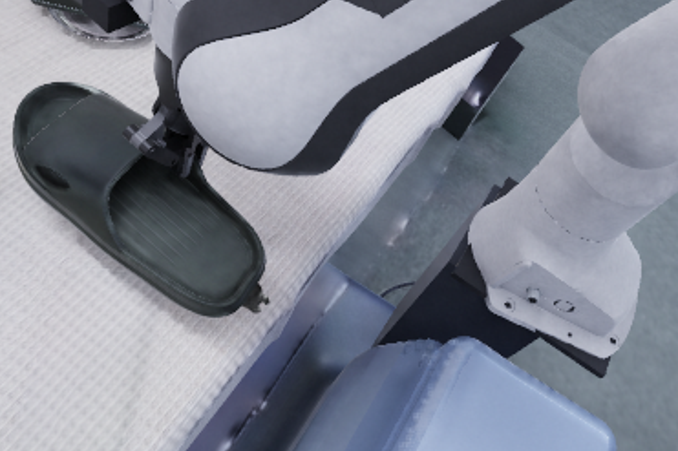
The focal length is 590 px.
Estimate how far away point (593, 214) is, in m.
0.542
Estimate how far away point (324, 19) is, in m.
0.225
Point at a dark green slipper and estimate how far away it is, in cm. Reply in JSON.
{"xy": [92, 190], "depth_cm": 47.8}
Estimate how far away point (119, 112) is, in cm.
52.4
